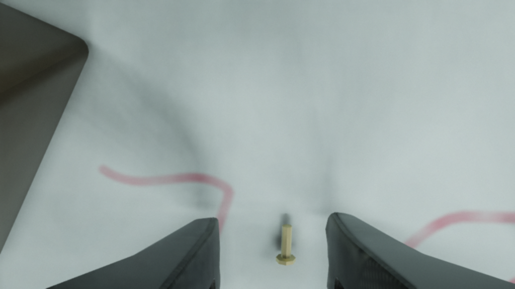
Using the gripper's own axes, the move from the fingertips to pixel (287, 164) is 0.3 cm right, 1.3 cm up and 1.0 cm forward.
Relative to the jaws, the side-to-side position of the small metal fastener is 0.3 cm right.
For alignment with pixel (84, 76), the direction of travel is left.
The remaining forward travel before the fingers are even with the small metal fastener is 0.6 cm.
Straight-line range from the fingertips to pixel (68, 221): 4.9 cm.
The vertical component of pixel (84, 76)'s offset from the gripper axis, in the wrist image, is 3.3 cm up.
